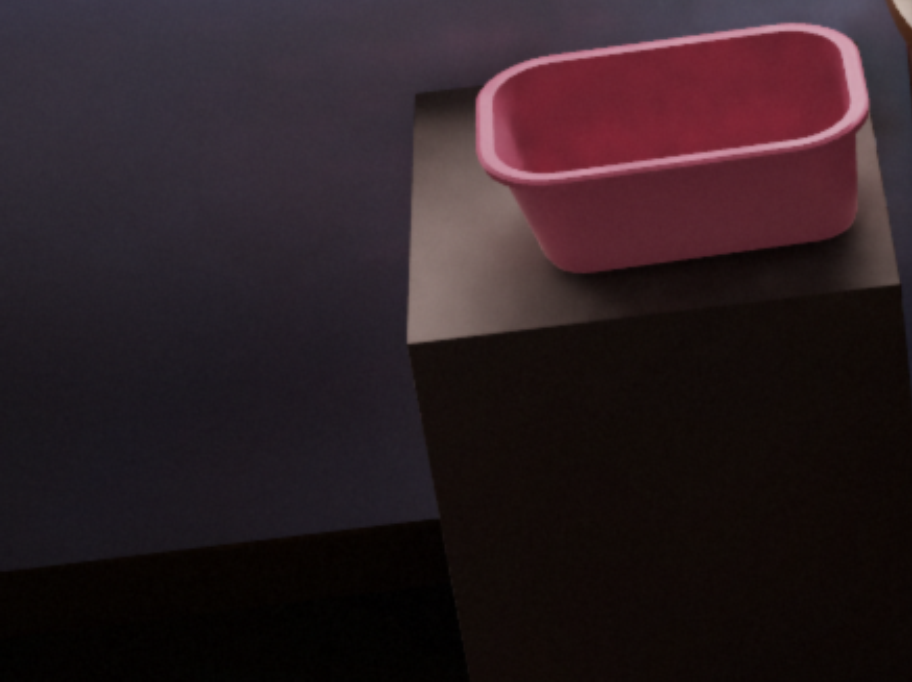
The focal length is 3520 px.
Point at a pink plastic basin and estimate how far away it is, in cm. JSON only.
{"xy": [691, 105], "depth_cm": 312.0}
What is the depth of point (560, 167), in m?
3.13
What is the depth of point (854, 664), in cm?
318.8
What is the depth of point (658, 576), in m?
3.12
